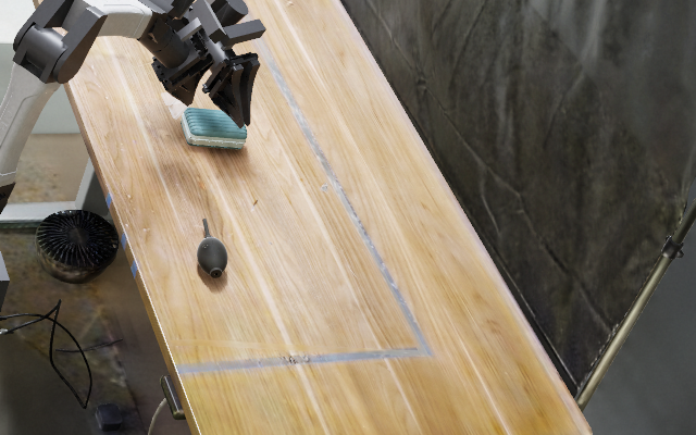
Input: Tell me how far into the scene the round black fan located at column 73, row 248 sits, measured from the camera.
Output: It's 3.58 m away.
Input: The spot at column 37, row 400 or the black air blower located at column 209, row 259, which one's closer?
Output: That's the black air blower located at column 209, row 259.
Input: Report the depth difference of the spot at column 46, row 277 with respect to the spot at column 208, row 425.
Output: It's 1.33 m farther away.
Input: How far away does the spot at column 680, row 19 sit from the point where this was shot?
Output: Maybe 2.47 m.
